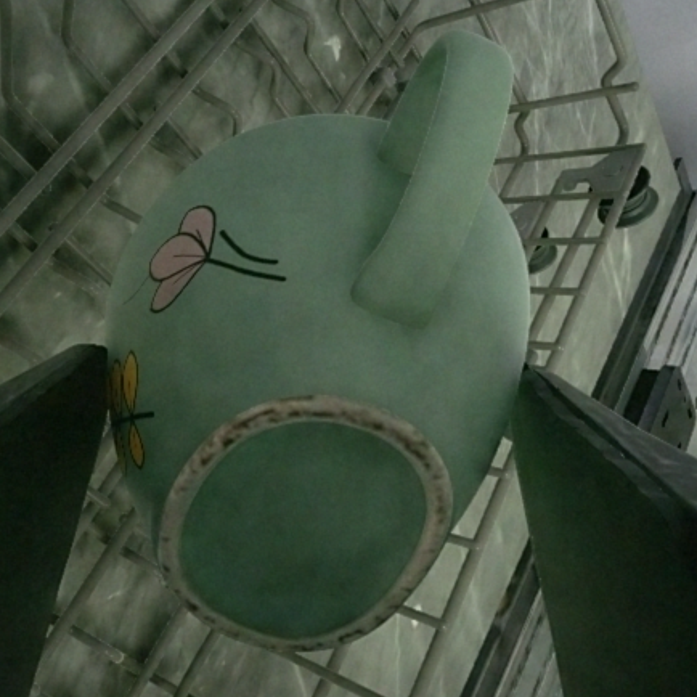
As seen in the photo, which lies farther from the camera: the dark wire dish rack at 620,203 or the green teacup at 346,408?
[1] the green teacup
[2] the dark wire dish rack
2

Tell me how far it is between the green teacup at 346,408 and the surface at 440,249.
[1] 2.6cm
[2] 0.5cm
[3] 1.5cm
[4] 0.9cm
1

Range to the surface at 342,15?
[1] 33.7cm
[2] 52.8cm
1

